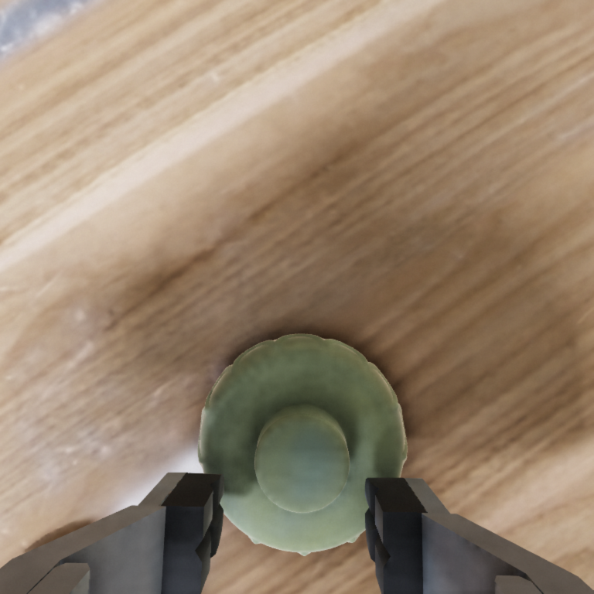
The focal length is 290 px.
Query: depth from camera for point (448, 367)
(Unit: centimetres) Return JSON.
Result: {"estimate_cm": 10.5}
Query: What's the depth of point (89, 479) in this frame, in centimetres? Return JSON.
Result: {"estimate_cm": 10.4}
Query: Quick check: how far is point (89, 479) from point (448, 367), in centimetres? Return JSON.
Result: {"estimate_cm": 13.4}
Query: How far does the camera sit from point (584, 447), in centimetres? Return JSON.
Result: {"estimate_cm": 10.3}
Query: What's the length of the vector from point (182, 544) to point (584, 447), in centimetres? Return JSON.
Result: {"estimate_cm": 13.2}
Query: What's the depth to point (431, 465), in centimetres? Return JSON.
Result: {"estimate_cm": 10.3}
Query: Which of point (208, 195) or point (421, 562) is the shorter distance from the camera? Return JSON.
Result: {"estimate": "point (421, 562)"}
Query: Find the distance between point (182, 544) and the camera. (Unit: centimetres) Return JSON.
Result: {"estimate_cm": 6.2}
